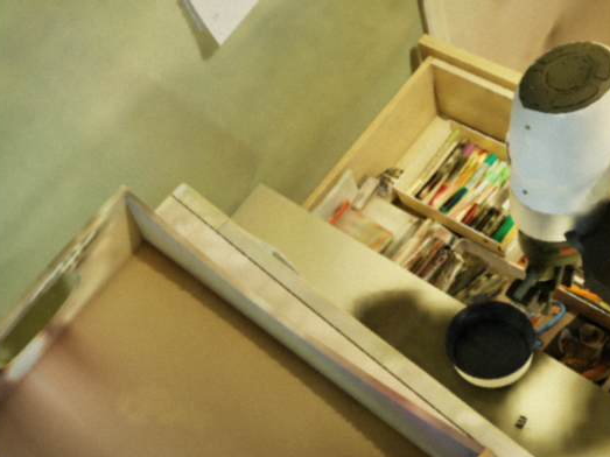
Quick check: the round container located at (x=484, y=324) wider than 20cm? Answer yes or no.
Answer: No
